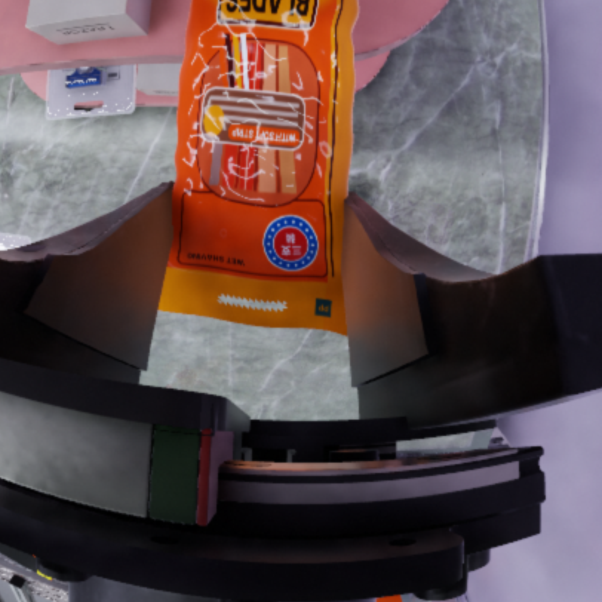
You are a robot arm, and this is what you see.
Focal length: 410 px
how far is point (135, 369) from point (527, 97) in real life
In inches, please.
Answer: 17.7
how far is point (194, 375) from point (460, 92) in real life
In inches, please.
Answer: 16.2
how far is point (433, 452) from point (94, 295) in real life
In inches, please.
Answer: 19.7
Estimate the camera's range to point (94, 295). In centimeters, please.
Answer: 8.3
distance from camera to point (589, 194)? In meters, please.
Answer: 0.374
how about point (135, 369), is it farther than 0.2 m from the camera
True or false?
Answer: false
